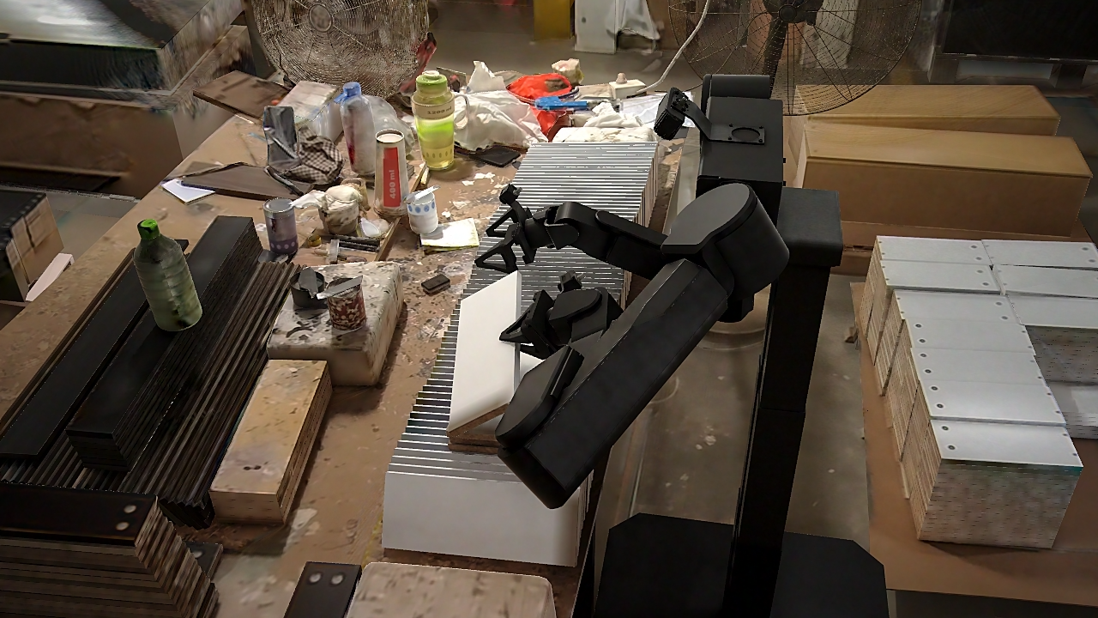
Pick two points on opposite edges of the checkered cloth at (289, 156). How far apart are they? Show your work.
True size: about 15.1 cm
Edges: (272, 177), (311, 130)
Size in the image = sqrt((311 - 272)^2 + (177 - 130)^2) = 61 px
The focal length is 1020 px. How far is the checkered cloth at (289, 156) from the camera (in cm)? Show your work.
Distance = focal length * true size / size in the image = 1020 * 15.1 / 61 = 252.5 cm
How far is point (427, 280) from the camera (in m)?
2.142
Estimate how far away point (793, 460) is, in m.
1.684
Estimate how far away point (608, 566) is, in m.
2.229
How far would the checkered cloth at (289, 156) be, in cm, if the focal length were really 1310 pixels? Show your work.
Distance = focal length * true size / size in the image = 1310 * 15.1 / 61 = 324.3 cm
